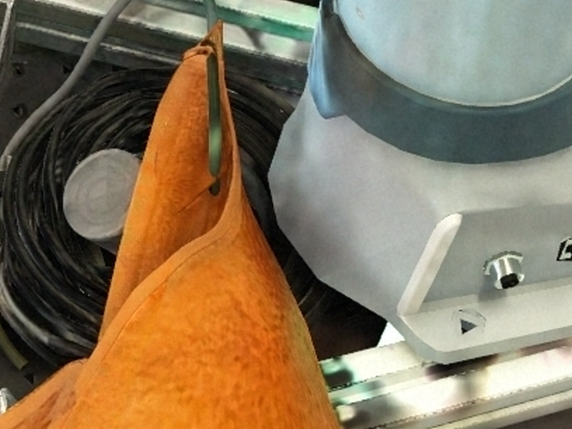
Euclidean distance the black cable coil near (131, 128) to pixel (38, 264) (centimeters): 8.7
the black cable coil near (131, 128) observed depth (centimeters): 85.6
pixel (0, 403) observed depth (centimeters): 80.6
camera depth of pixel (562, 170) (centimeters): 74.1
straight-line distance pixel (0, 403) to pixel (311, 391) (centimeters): 14.5
